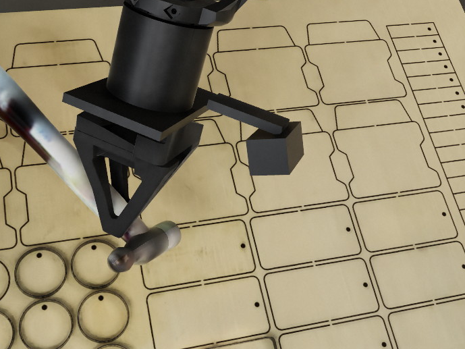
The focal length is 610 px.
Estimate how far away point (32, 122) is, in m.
0.422
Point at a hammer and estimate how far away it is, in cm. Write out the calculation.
Pixel: (73, 171)
Endpoints: (12, 130), (37, 106)
Span in pixels = √((37 − 12)² + (130 − 106)²) = 35 px
True span ≈ 2.4 cm
Distance from the camera = focal length × true span ÷ span in pixels = 610 × 2.4 ÷ 35 = 41.8 cm
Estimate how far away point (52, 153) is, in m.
0.419
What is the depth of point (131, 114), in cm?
35.1
